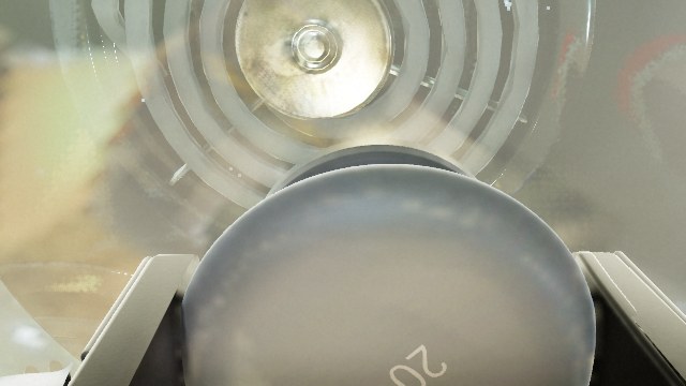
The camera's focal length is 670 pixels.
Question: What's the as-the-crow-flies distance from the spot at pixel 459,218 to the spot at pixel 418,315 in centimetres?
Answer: 1.2 cm

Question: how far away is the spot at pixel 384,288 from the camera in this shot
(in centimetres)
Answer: 7.5 cm

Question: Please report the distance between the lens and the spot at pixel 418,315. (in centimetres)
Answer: 7.6 cm

